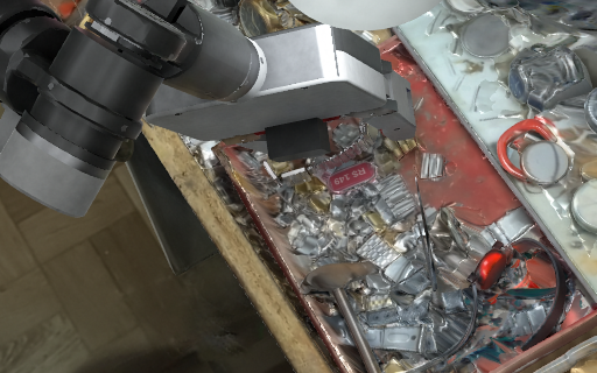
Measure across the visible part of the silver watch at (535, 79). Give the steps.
Actual span ≈ 6.3 cm
Edge pixels: (506, 93), (580, 59)
Span in the image = √((580 − 506)² + (93 − 59)²) = 81 px
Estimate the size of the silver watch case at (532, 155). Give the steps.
Actual span ≈ 5.4 cm
Edge pixels: (511, 127), (552, 182)
Span in the image = √((552 − 511)² + (182 − 127)²) = 69 px
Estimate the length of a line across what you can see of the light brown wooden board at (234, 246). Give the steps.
Actual span ≈ 2.5 cm
Edge pixels: (221, 255), (247, 239)
Span in the image = √((247 − 221)² + (255 − 239)²) = 31 px
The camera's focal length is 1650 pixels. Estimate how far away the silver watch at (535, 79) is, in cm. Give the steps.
Distance = focal length × actual span / span in the image = 1650 × 6.3 / 81 = 128.3 cm
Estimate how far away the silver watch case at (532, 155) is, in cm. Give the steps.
Distance = focal length × actual span / span in the image = 1650 × 5.4 / 69 = 129.1 cm
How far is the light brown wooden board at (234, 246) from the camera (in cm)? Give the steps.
Distance = focal length × actual span / span in the image = 1650 × 2.5 / 31 = 133.1 cm
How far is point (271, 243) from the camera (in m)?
1.331
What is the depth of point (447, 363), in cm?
127.6
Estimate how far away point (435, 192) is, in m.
1.340
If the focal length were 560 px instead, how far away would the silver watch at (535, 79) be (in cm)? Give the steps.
Distance = focal length × actual span / span in the image = 560 × 6.3 / 81 = 43.6 cm
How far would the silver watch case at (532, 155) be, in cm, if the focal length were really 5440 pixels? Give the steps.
Distance = focal length × actual span / span in the image = 5440 × 5.4 / 69 = 425.7 cm
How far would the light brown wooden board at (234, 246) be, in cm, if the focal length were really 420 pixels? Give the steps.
Distance = focal length × actual span / span in the image = 420 × 2.5 / 31 = 33.9 cm
